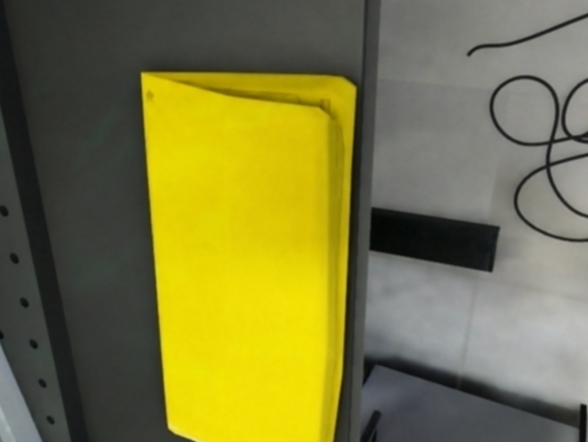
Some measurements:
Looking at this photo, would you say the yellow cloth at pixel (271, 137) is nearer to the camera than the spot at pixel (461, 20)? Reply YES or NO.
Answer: YES
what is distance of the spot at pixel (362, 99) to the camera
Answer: 21.4 cm.
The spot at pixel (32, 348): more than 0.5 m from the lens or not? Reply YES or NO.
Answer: NO
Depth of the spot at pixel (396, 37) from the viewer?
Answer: The spot at pixel (396, 37) sits about 91.1 cm away.
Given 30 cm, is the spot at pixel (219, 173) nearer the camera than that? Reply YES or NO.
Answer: YES
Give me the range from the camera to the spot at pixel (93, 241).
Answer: 29.4 cm.
